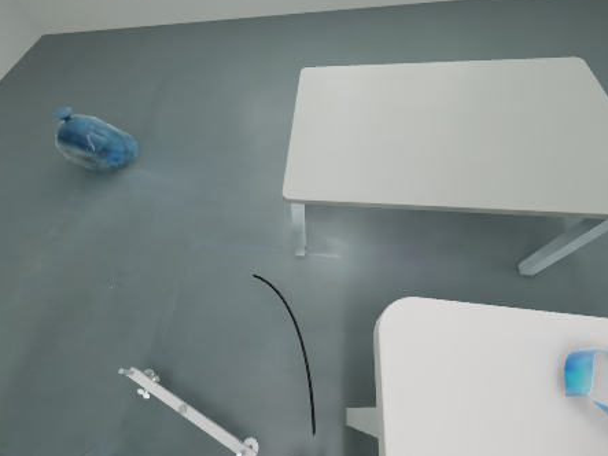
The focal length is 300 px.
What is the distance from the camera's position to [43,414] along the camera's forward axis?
0.824 metres

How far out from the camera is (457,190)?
745 millimetres

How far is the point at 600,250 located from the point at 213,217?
1.336 metres

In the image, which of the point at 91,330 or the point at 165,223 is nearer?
the point at 91,330

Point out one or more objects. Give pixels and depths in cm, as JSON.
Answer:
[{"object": "blue sack", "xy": [87, 151], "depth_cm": 117.2}, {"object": "curled blue strip", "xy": [575, 383], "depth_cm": 22.3}, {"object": "white table", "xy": [464, 138], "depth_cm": 83.0}, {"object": "white levelling bar", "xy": [159, 392], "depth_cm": 77.5}]

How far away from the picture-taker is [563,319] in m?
0.260

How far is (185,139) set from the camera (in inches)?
56.92

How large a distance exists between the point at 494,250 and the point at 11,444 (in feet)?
5.472

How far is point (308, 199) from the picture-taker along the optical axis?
28.96 inches

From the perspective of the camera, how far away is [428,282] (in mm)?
1067

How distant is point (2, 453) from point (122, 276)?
609 mm

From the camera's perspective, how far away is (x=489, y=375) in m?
0.238

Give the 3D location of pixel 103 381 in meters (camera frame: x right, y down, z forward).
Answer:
(-0.658, 0.498, 0.878)

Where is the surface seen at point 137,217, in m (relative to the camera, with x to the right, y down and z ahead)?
(-0.735, -0.045, 1.202)

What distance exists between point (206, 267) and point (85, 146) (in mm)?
770

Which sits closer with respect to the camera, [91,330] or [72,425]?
[72,425]

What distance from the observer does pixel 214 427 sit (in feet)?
2.427

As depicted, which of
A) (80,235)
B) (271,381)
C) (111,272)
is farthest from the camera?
(80,235)
